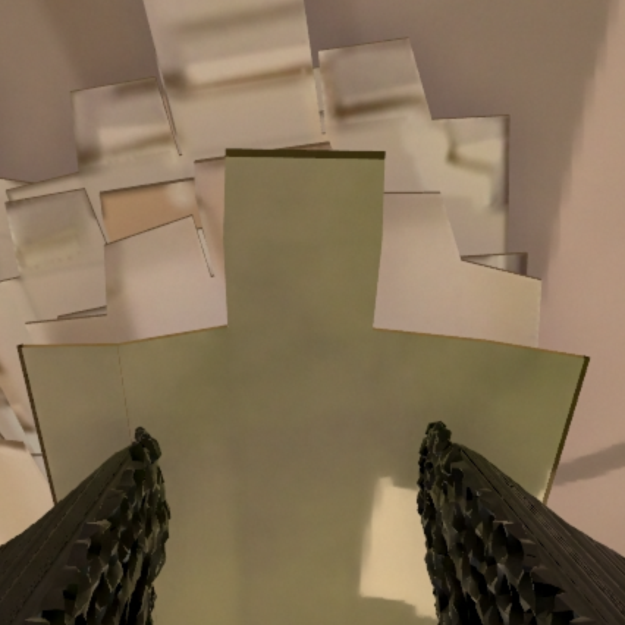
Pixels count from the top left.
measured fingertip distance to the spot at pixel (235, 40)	6.1 centimetres
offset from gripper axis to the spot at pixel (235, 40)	0.8 centimetres left, 5.8 centimetres up
